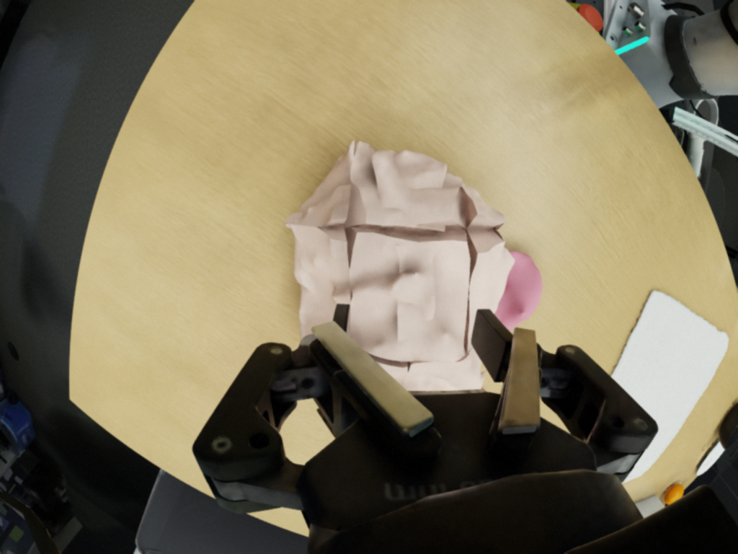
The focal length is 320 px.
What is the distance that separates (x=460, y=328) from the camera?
204 millimetres

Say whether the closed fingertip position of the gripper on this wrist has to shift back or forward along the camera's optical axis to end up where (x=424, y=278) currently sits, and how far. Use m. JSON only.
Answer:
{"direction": "forward", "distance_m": 0.022}

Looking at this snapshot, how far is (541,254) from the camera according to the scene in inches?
12.16

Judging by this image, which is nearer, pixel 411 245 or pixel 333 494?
pixel 333 494

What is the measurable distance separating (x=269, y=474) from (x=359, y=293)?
0.146m

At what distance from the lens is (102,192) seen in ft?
0.915

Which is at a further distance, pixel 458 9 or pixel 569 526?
pixel 458 9

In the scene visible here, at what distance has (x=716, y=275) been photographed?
32.0 cm

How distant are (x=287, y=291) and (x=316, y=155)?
0.450ft

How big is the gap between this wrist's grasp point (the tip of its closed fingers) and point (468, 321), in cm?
5.8

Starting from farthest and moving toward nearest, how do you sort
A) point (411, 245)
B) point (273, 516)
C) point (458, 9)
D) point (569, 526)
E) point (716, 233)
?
point (273, 516)
point (716, 233)
point (458, 9)
point (411, 245)
point (569, 526)

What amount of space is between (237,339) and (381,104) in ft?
0.941

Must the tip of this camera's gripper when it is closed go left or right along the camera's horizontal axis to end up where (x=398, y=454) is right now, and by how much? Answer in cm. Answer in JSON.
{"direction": "left", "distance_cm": 1.6}

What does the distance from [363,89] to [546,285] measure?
0.277 m

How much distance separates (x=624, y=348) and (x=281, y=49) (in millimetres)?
556

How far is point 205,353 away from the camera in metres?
0.344

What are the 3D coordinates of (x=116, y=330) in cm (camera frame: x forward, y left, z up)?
(33.6, 34.0, -7.1)

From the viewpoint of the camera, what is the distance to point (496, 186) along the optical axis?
0.941 ft

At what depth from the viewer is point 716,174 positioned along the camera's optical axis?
2.439 feet

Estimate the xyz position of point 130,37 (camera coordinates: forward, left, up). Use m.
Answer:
(0.949, 1.171, 1.174)

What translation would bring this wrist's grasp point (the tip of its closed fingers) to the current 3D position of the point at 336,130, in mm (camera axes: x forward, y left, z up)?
(98, 53, 154)

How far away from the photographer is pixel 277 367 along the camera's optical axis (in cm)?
10.4

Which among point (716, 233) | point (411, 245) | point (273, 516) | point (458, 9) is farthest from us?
point (273, 516)

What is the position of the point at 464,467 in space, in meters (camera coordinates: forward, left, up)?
(0.068, -0.024, -0.047)

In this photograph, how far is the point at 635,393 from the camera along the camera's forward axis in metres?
0.379

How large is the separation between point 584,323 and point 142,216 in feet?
1.761
